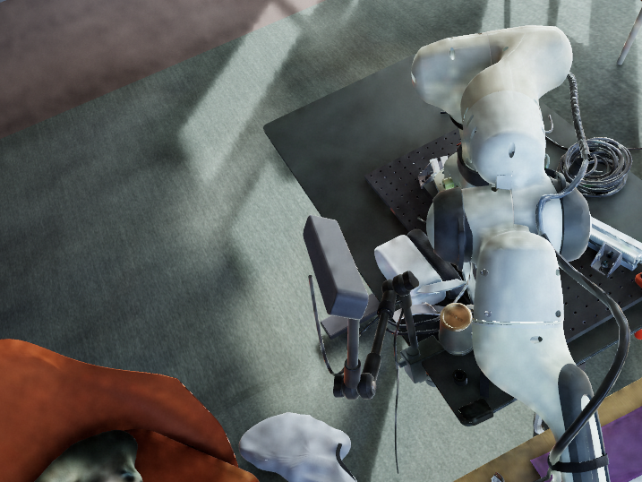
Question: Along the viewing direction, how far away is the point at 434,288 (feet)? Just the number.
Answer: 4.1

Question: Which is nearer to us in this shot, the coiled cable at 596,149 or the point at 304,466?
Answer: coiled cable at 596,149

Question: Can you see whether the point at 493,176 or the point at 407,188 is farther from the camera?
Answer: point at 407,188

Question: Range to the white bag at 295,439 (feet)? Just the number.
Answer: 6.6

